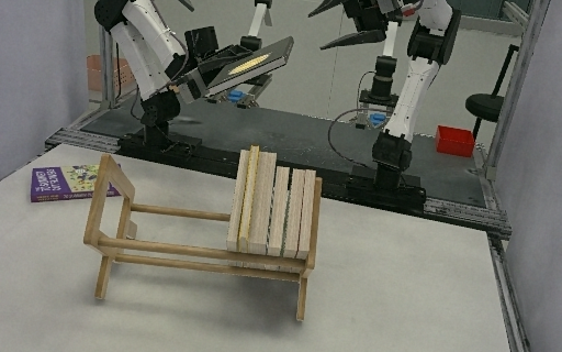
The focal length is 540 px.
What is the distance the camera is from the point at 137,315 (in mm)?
893

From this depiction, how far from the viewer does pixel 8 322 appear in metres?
0.848

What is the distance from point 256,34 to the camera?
2.016 m

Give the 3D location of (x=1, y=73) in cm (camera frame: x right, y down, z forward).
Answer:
(-64.1, -23.5, 123.8)

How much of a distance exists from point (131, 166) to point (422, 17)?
2.580ft

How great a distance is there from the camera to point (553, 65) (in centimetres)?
121.8

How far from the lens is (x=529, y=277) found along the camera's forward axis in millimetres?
1096

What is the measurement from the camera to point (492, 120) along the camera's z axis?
252.4 centimetres

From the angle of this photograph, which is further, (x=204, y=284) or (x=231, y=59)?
(x=231, y=59)

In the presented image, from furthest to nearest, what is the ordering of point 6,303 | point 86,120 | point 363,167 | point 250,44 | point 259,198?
point 250,44, point 86,120, point 363,167, point 6,303, point 259,198

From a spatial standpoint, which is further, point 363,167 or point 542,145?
point 363,167

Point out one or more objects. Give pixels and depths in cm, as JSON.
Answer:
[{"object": "purple book", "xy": [63, 186], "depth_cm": 120.3}, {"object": "wooden shelf", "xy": [120, 180], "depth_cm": 93.3}, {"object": "yellow book", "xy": [250, 191], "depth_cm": 80.8}, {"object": "red tray", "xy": [459, 143], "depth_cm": 163.0}]

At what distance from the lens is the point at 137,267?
1004 mm

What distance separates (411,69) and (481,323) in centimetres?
60.1

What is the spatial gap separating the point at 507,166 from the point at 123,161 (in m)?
1.006

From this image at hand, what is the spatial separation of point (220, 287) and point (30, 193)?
526 millimetres

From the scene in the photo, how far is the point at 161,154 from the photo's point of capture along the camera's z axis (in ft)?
4.652

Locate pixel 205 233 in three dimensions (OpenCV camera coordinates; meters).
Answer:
(-0.157, 0.121, 1.129)
